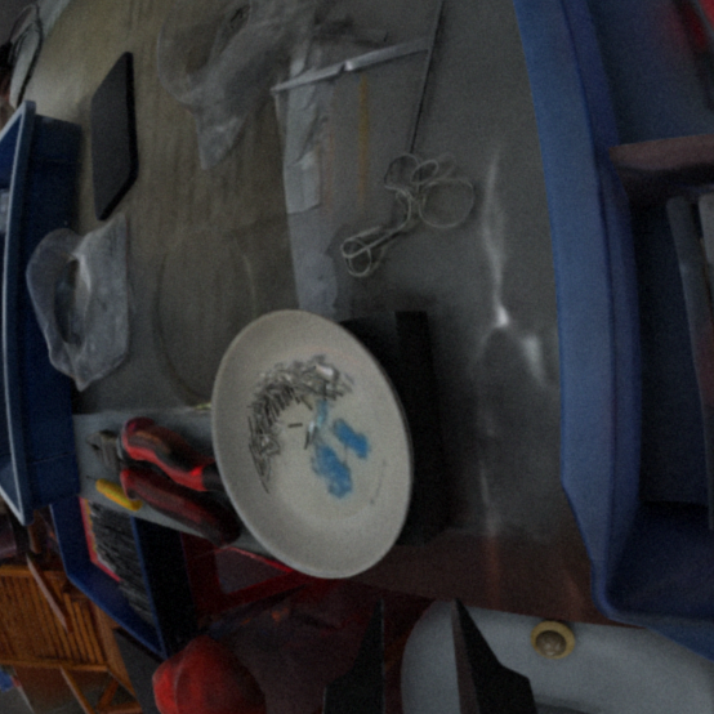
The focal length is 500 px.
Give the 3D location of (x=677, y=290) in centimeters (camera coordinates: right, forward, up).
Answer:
(11.3, 15.1, 2.6)

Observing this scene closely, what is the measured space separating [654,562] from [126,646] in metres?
1.018

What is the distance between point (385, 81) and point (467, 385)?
15.9cm

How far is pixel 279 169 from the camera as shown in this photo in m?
0.277

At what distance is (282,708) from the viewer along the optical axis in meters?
1.333

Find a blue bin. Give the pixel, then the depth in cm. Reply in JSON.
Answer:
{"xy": [13, 369], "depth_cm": 39.8}

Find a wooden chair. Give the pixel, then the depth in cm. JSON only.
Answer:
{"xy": [68, 588], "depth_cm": 122.6}

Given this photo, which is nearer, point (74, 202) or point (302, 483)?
point (302, 483)

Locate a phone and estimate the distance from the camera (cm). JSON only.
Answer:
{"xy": [115, 102], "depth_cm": 38.6}

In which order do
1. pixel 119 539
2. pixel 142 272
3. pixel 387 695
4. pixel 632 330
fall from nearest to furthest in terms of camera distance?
pixel 632 330, pixel 142 272, pixel 119 539, pixel 387 695

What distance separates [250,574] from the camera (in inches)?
52.21

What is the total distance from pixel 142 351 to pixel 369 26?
0.293 m

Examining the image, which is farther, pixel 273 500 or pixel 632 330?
pixel 273 500

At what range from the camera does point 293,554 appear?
229 mm

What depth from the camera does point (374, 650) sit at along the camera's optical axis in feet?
0.326

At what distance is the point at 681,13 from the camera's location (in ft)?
0.439

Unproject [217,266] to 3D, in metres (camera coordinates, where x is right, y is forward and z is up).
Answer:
(-0.091, 0.315, 0.060)

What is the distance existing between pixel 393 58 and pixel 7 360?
41.4 cm

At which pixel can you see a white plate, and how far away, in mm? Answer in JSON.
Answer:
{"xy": [334, 531], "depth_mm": 225}

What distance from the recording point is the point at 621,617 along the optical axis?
0.349 feet

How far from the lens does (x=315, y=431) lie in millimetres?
225

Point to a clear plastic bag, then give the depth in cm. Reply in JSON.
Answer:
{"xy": [202, 63], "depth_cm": 30.2}
